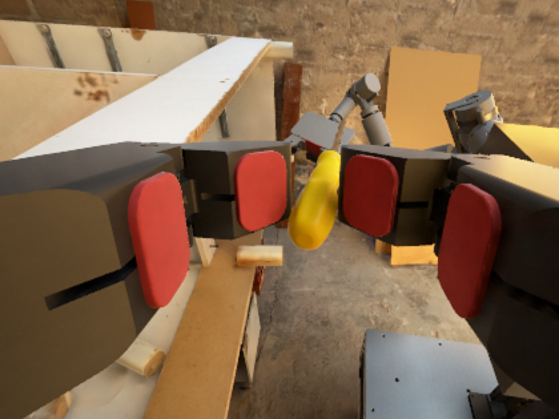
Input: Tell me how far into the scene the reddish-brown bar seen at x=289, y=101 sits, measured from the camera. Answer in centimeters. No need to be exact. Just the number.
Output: 180
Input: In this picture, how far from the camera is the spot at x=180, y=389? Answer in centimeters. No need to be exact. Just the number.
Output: 57
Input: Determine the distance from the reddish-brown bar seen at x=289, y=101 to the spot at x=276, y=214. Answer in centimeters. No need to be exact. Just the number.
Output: 179
